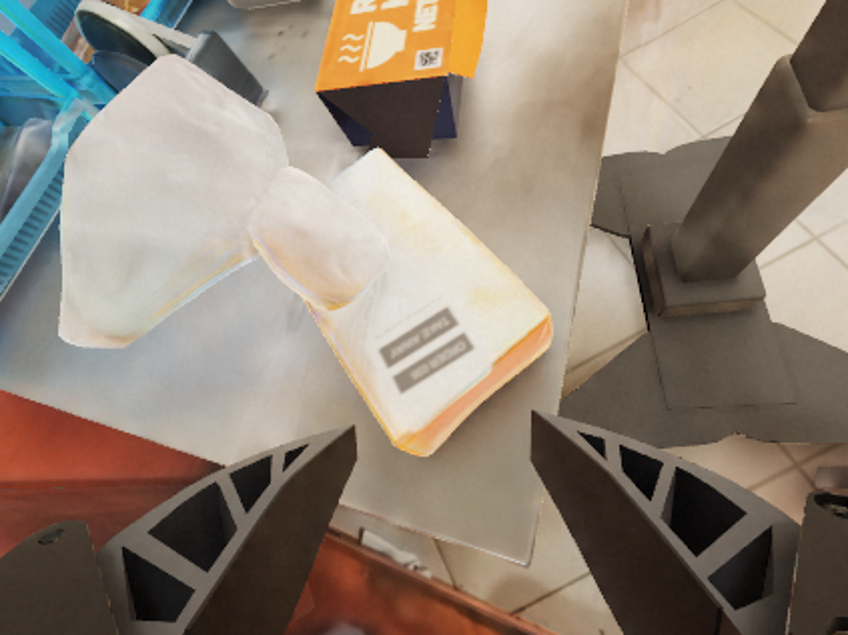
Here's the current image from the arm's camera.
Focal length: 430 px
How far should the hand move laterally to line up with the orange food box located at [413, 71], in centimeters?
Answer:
It's 1.3 centimeters to the left.
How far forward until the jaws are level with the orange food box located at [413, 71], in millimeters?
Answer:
About 244 millimeters.
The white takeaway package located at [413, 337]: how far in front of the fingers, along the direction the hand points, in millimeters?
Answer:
Still 134 millimeters.
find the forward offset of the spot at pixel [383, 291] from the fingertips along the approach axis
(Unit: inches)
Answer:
6.0 inches ahead.
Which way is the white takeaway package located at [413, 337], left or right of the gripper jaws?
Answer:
It's left for the white takeaway package located at [413, 337].
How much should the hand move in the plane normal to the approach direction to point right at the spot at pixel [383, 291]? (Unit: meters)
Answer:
The sideways and vertical offset from the gripper's axis to the spot at pixel [383, 291] is 0.030 meters to the left and 0.018 meters up.
